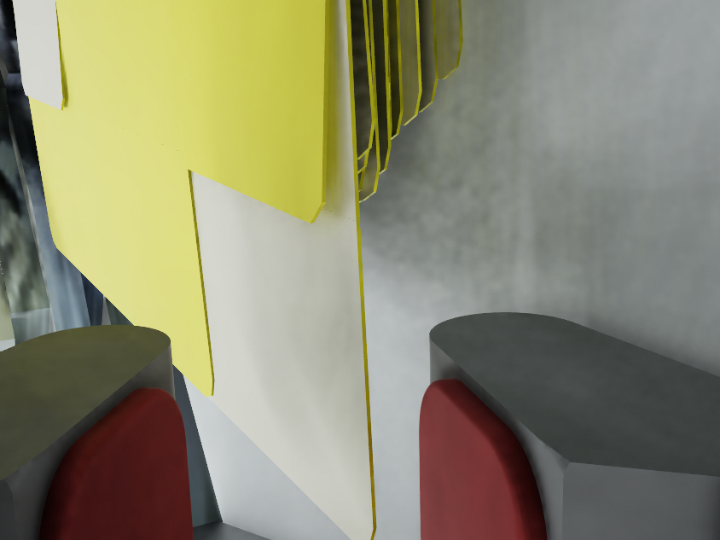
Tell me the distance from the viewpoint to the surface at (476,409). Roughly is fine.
9 centimeters.
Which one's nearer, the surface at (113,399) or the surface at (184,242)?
The surface at (113,399).
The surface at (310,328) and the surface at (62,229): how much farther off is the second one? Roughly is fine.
13 centimeters.
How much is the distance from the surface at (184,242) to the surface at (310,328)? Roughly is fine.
5 centimeters.
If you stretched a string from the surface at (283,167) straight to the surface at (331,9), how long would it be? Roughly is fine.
2 centimeters.
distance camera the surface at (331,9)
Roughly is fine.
10 centimeters.
